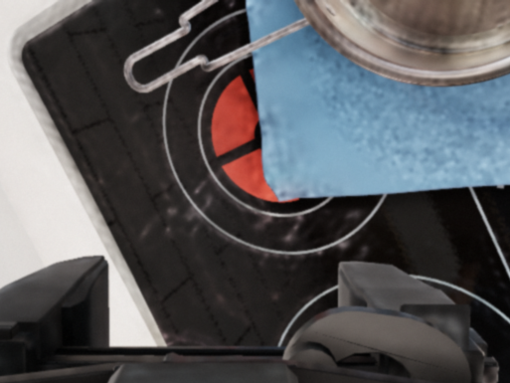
Operator check: the silver metal pot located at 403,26 left or right of TCP?
right
Give the lateral move that would center the gripper on pixel 219,133. Measure in centimeters.
left by 0.5
Going 20 centimeters along the direction the fingers point: short of the silver metal pot still? Yes or no?
No
